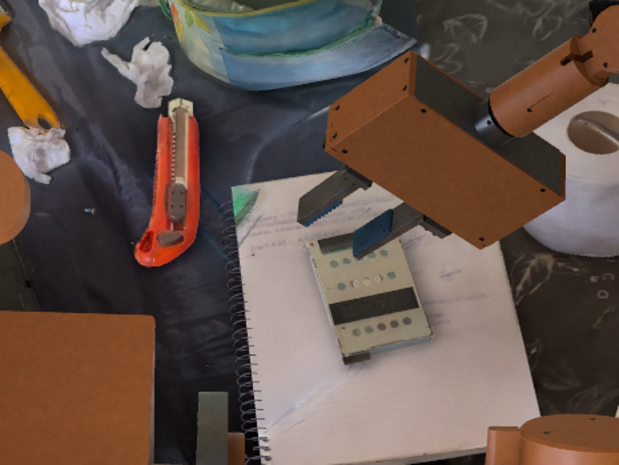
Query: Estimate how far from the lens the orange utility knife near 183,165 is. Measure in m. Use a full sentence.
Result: In camera coordinates, the orange utility knife near 183,165 has a depth of 2.10 metres.
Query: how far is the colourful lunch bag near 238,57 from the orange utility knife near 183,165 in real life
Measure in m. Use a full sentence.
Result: The straight-line distance between the orange utility knife near 183,165 and the colourful lunch bag near 238,57 is 0.10 metres.
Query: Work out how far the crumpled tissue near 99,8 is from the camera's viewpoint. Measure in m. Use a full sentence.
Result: The range from the camera to the crumpled tissue near 99,8 is 2.19 metres.
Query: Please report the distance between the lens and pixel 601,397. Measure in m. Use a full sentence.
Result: The camera's distance to pixel 601,397 comes out to 2.00 metres.
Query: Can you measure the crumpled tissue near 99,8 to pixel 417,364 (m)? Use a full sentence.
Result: Between the crumpled tissue near 99,8 and pixel 417,364, the distance is 0.45 metres.
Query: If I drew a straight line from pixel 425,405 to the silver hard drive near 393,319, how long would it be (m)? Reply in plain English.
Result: Straight-line distance, pixel 425,405 to the silver hard drive near 393,319: 0.08 metres.
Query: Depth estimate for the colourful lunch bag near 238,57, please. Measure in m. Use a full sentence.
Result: The camera sees the colourful lunch bag near 238,57 at a depth of 2.12 metres.
